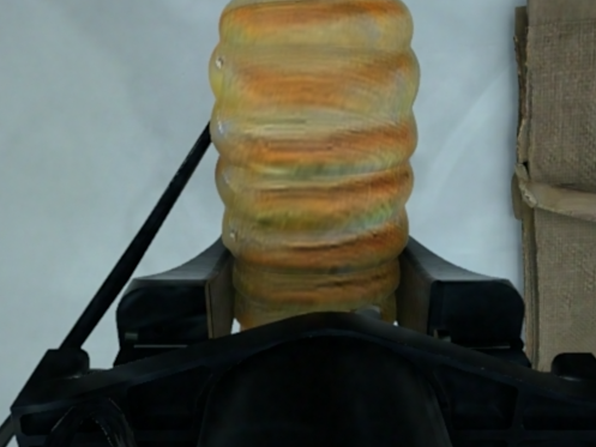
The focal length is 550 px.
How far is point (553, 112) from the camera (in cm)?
29.5
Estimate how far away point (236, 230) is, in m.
0.181
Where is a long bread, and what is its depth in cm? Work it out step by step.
Pixel: (311, 92)
Edges: (217, 151), (417, 147)
Size in the image = √((417 − 217)² + (151 − 147)²) = 200 px
Real size ≈ 6.2 cm
Depth = focal length × real size ÷ size in the image = 550 × 6.2 ÷ 200 = 17.1 cm
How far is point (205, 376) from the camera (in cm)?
12.7
